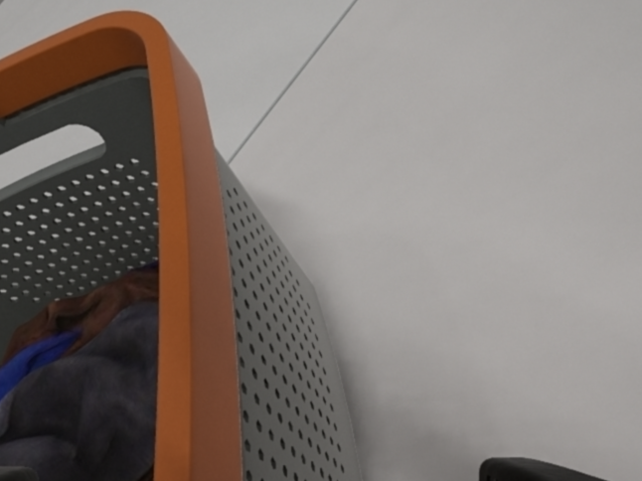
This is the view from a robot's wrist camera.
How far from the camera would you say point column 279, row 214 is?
0.449 m
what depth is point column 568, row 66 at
0.425 m
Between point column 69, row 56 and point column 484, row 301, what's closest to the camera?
point column 69, row 56
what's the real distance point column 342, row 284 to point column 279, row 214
0.082 m
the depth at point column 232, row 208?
0.281 m
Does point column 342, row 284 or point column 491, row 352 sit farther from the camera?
point column 342, row 284
